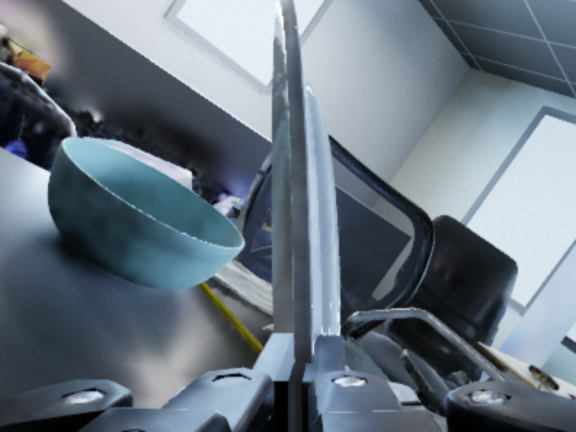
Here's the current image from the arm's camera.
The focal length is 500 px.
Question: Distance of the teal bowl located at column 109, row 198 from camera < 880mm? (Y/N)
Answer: Y

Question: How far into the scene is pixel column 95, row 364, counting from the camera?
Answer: 297mm

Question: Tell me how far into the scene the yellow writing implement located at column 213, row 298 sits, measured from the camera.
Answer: 478mm

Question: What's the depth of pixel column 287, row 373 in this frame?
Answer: 83mm

